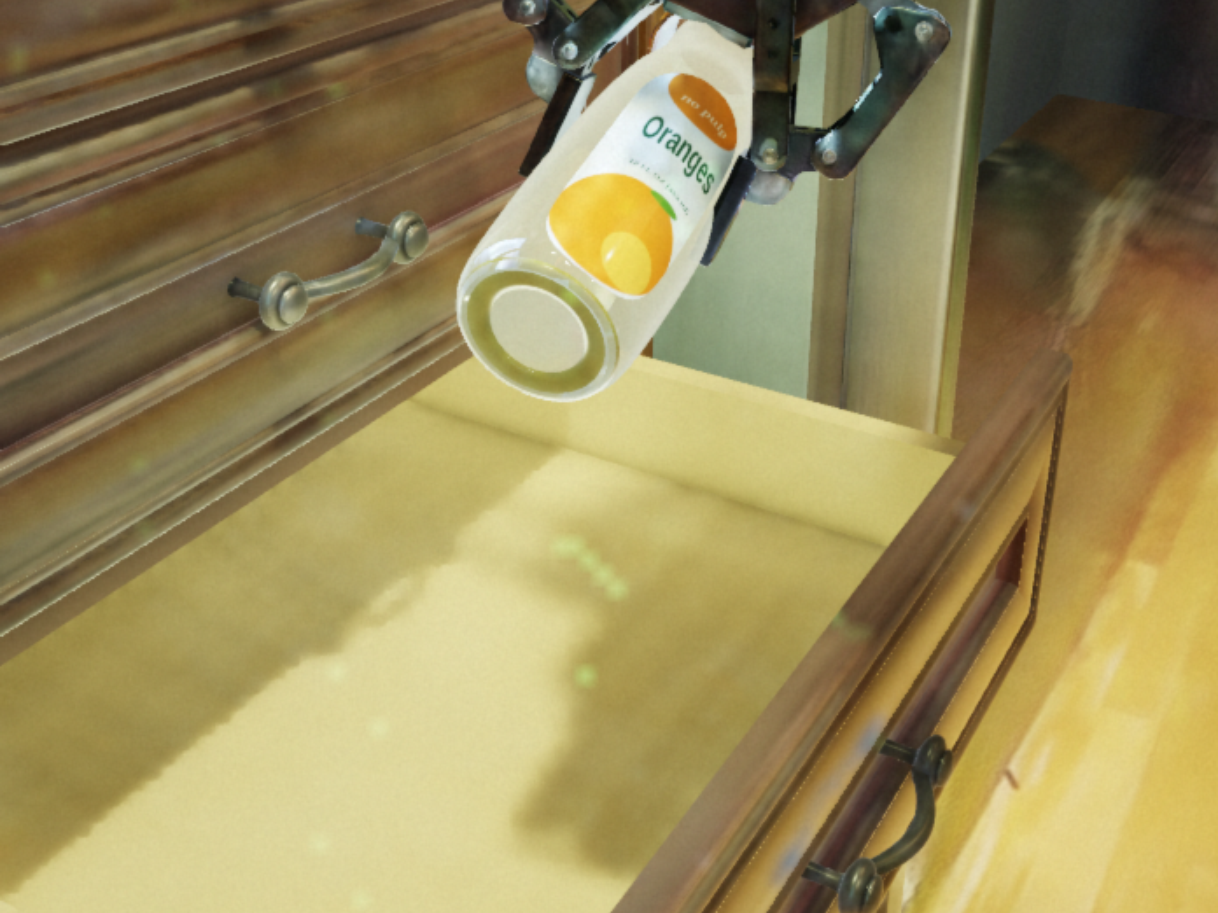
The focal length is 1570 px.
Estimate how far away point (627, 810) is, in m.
0.620
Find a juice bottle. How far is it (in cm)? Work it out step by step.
Position in the image: (587, 224)
Endpoints: (546, 157), (697, 265)
Span in the image = √((697 - 546)² + (265 - 157)²) = 186 px
Actual span ≈ 5.7 cm
Depth = focal length · actual span / span in the image = 1570 · 5.7 / 186 = 48.1 cm
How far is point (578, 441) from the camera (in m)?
0.875
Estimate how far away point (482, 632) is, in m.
0.724
